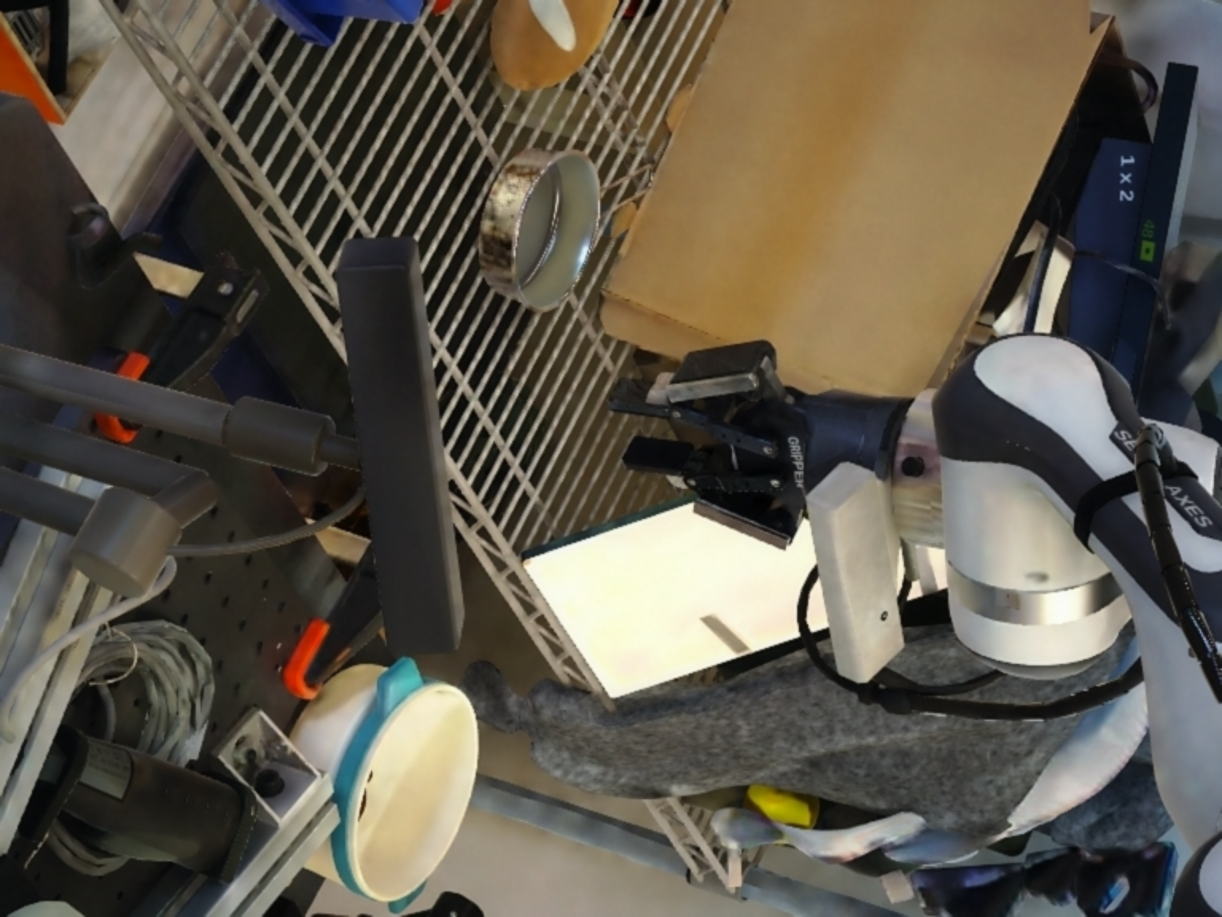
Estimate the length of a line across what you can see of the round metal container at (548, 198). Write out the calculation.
Real span: about 9.8 cm
Edge pixels: (492, 289), (590, 160)
Span in pixels = sqrt((590 - 492)^2 + (289 - 160)^2) = 162 px
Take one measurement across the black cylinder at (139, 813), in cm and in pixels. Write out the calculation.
Real span: about 5.2 cm
Edge pixels: (126, 856), (157, 758)
Span in pixels = sqrt((157 - 126)^2 + (856 - 758)^2) = 103 px
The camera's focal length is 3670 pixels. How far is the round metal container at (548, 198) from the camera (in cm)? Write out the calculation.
Distance = focal length * real span / span in pixels = 3670 * 9.8 / 162 = 222.0 cm
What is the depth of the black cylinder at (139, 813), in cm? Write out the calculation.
Distance = focal length * real span / span in pixels = 3670 * 5.2 / 103 = 185.3 cm
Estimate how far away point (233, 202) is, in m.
2.60
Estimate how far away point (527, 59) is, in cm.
205.9
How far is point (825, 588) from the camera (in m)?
1.99
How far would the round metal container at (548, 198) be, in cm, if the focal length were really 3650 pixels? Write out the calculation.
Distance = focal length * real span / span in pixels = 3650 * 9.8 / 162 = 220.8 cm
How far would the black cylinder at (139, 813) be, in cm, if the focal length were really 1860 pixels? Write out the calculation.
Distance = focal length * real span / span in pixels = 1860 * 5.2 / 103 = 93.9 cm
